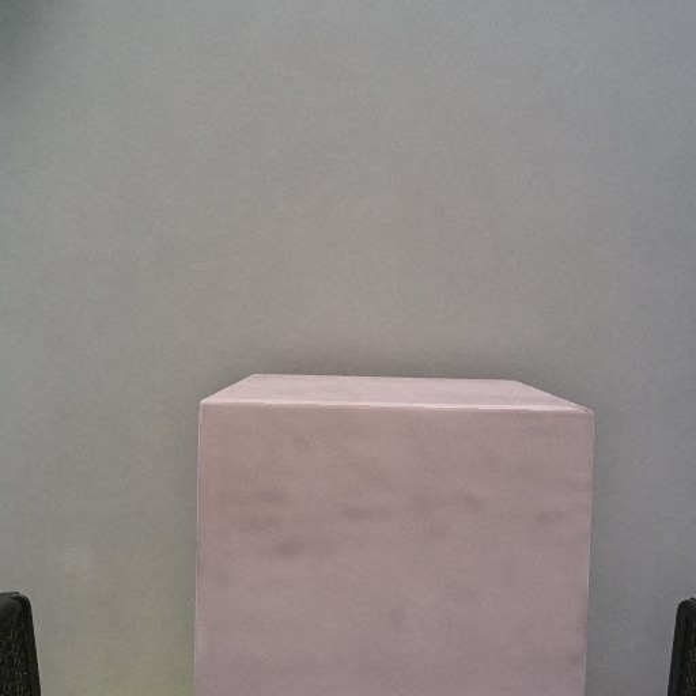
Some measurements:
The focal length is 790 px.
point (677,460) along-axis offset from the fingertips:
2.5 inches
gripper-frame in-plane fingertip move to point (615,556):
2.3 inches to the right; 0.7 inches down
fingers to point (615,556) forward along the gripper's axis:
2.3 inches
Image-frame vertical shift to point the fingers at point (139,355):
up
